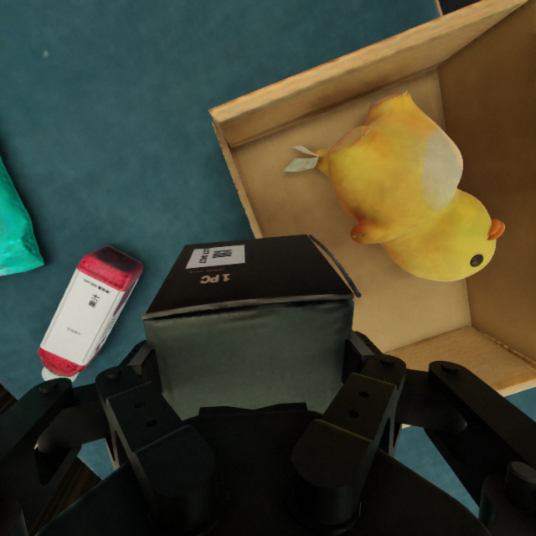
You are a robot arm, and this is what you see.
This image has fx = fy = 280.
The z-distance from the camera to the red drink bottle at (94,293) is 0.310 metres.
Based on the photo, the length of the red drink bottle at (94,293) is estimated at 0.165 metres.
